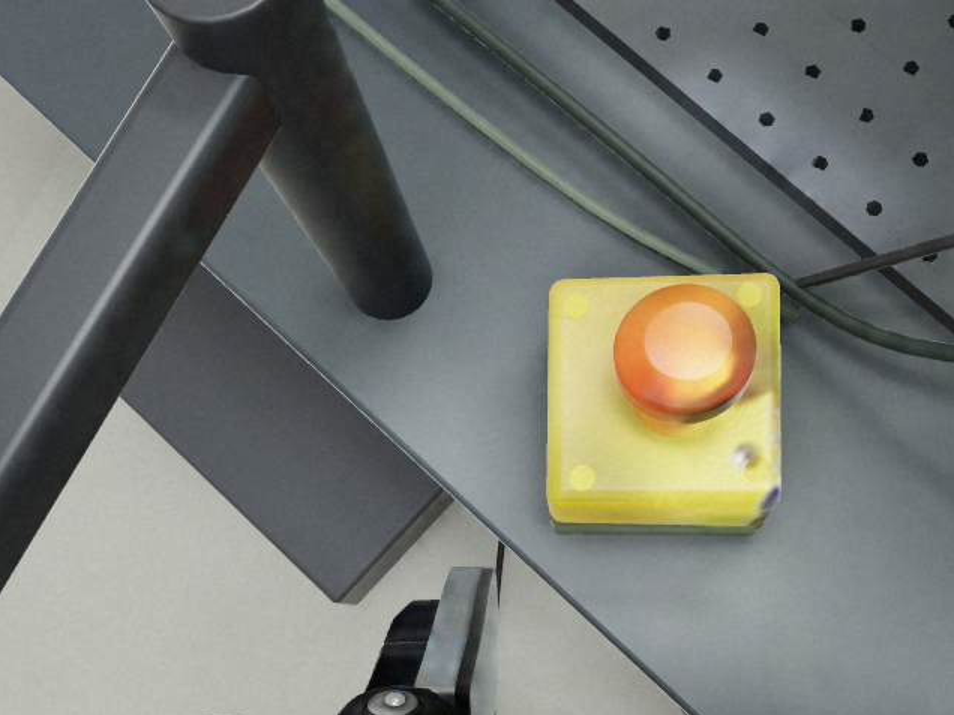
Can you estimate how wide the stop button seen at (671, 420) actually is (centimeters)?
7.0

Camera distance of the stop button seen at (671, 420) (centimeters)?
28.4

